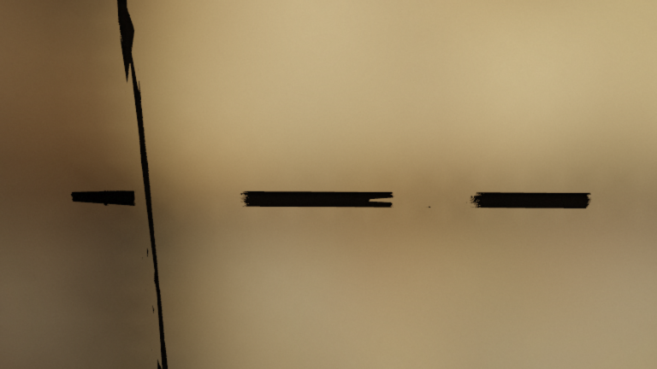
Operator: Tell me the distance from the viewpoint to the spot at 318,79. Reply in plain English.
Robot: Maybe 43.7 in.
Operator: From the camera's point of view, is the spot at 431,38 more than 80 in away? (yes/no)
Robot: No
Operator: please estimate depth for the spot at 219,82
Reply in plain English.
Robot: It's 44.0 in away.
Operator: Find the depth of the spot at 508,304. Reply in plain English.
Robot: It's about 46.3 in away.
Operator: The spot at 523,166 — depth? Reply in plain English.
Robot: It's about 44.2 in away.
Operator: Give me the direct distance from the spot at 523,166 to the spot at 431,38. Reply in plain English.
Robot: They're about 5.2 in apart.
